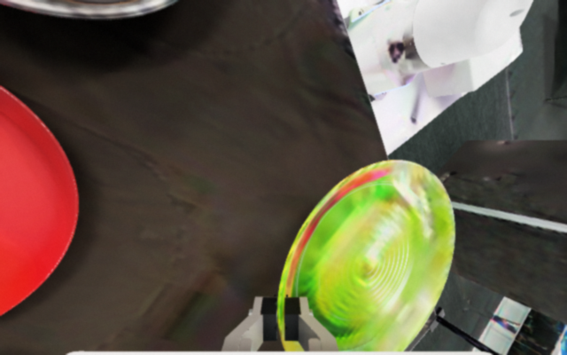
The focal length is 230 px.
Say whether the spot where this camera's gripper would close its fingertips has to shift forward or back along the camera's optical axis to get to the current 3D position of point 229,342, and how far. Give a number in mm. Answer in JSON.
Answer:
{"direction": "back", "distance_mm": 39}

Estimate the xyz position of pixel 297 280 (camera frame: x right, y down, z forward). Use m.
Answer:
(0.010, 0.076, 0.169)

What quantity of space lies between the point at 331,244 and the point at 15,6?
0.243 meters

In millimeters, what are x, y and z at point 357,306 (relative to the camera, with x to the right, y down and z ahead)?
(66, 115, 204)

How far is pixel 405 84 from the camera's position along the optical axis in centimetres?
43.2

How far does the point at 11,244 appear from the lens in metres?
0.167

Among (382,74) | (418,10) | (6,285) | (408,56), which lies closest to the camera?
(6,285)

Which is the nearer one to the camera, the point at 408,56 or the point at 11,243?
the point at 11,243

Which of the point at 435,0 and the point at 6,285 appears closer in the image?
the point at 6,285

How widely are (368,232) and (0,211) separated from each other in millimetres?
275

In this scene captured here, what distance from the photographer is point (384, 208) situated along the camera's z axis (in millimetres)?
198

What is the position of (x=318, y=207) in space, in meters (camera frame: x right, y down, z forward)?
(0.022, 0.019, 0.143)

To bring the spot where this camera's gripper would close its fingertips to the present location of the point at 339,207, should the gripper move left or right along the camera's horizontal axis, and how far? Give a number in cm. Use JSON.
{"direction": "right", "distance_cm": 4.5}

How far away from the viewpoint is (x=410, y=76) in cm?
41.3

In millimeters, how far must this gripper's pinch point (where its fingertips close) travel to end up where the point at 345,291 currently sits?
71

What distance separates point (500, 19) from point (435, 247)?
10.93 inches

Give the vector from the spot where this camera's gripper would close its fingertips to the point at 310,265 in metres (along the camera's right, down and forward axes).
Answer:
(0.022, -0.017, 0.023)

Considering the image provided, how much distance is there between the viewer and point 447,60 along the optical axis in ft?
1.114

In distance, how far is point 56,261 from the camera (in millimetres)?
164

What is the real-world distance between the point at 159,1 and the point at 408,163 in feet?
0.689

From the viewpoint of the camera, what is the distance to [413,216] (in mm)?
216

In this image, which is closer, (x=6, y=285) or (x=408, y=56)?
(x=6, y=285)

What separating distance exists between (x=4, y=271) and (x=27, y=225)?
35 millimetres

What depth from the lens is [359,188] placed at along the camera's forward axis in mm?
180

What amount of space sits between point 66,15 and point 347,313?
11.44 inches

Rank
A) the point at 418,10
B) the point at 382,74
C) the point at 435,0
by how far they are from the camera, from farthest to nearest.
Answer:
the point at 382,74 > the point at 418,10 > the point at 435,0

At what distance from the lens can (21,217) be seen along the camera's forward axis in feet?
0.549
